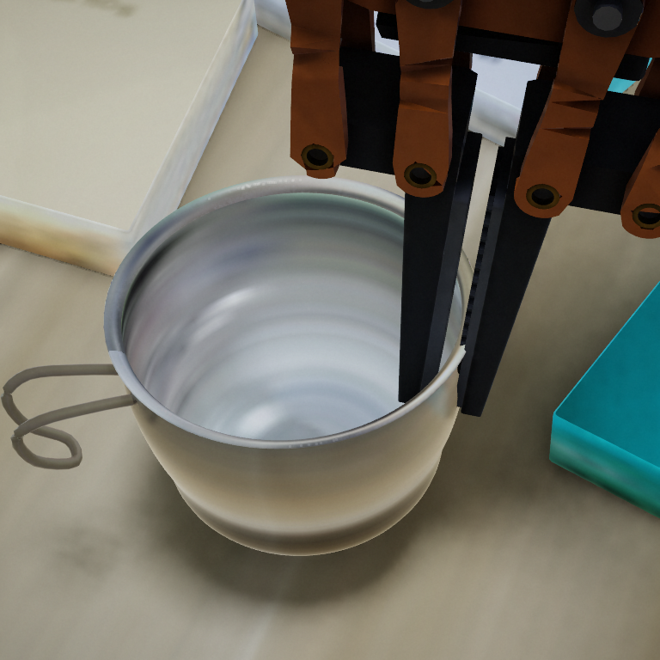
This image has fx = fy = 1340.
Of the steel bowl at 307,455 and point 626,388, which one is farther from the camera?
Point 626,388, by depth.
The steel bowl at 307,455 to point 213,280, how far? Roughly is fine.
It comes to 3 inches.
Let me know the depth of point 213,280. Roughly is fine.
About 13 inches.
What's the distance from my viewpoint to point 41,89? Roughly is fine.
Depth: 18 inches.
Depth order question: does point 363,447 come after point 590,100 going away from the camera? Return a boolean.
true
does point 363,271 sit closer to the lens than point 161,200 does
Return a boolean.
true
